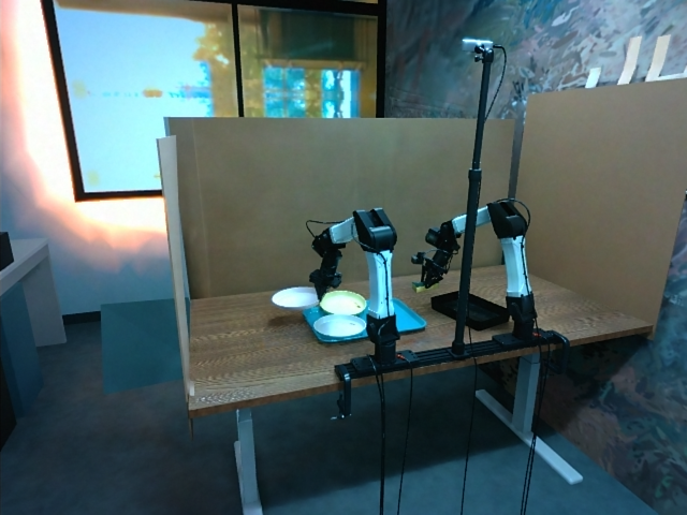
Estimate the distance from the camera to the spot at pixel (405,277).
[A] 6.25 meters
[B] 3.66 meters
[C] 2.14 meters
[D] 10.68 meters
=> C
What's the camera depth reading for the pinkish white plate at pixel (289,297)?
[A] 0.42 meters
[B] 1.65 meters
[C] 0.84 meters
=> B
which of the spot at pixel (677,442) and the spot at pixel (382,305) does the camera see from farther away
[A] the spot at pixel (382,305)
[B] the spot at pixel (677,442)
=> B
